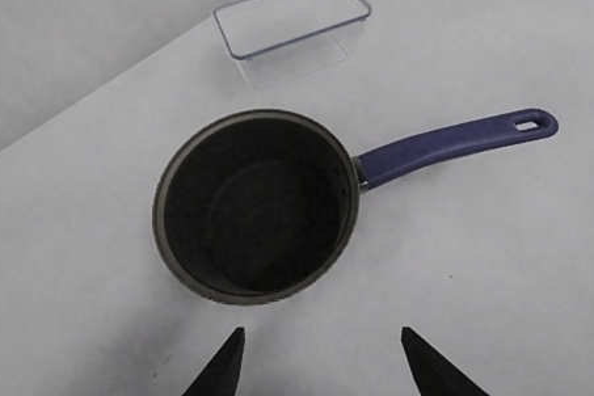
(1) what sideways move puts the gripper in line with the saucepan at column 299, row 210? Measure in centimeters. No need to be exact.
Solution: My estimate is 1 centimetre to the left.
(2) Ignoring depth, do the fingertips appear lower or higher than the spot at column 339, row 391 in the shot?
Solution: In the shot, the fingertips appear higher than the spot at column 339, row 391.
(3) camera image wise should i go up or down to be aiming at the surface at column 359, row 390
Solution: Shift down.
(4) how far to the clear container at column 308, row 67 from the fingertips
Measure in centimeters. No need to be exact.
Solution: Around 34 centimetres to the clear container at column 308, row 67.
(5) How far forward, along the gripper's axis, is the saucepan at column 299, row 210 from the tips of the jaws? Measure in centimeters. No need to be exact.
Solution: It's 16 centimetres.
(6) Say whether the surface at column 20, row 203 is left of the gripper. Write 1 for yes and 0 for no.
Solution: 1
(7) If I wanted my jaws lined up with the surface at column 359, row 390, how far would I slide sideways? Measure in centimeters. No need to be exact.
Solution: Approximately 4 centimetres to the right.
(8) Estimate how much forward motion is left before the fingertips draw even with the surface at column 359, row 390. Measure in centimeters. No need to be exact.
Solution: 6 centimetres from the fingertips.
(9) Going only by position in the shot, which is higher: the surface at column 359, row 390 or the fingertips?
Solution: In the shot, the fingertips appear higher than the surface at column 359, row 390.
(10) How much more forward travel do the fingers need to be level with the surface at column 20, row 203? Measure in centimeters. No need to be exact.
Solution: It's 20 centimetres.
